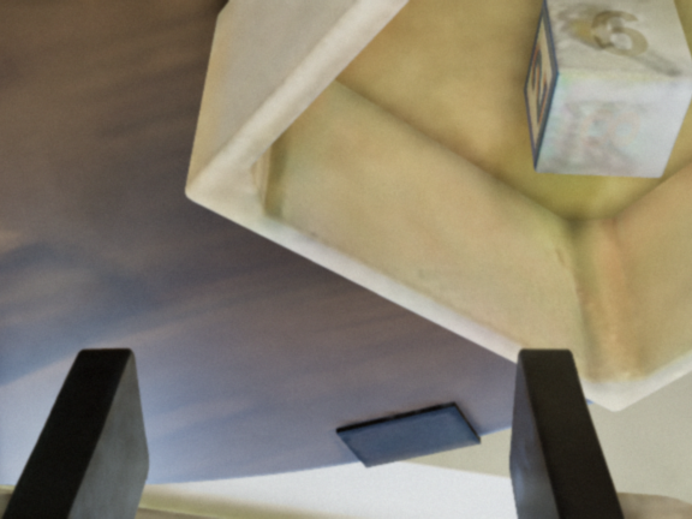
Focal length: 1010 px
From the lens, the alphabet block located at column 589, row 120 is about 0.221 metres away.
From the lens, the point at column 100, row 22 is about 0.252 metres away.
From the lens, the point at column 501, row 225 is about 0.266 metres away.
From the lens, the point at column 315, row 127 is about 0.238 metres away.
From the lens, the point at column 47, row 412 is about 0.388 metres away.
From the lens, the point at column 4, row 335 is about 0.352 metres away.
